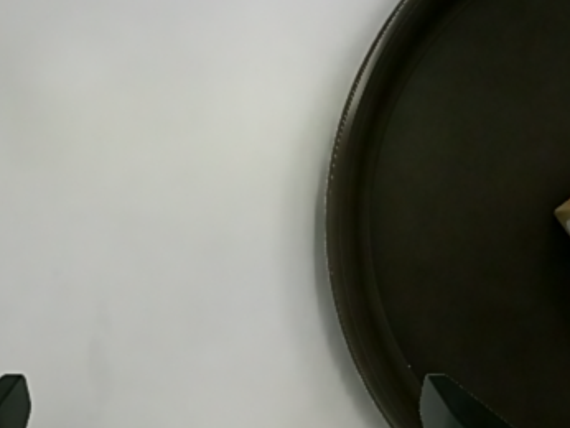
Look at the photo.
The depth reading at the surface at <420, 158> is 228mm.
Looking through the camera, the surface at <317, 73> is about 229mm away.
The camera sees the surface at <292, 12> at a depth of 229mm.
